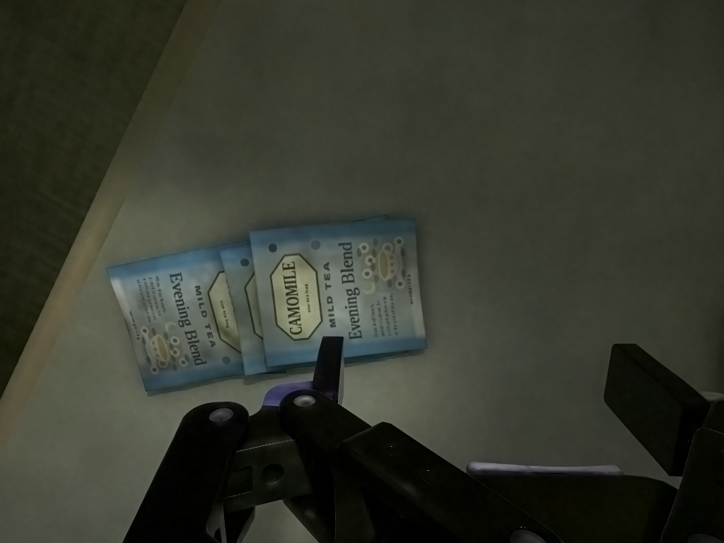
The actual distance between the light blue packet at 380,315 and point 100,209 is close to 5.6 inches.
The camera's distance to point 100,209 comes out to 8.7 inches.
The depth of the light blue packet at 380,315 is 8.7 inches.
Point 341,465 is at a depth of 3.4 inches.
Seen from the camera, point 380,508 lies at a depth of 3.6 inches.
The distance of point 341,465 from point 234,35 is about 7.2 inches.
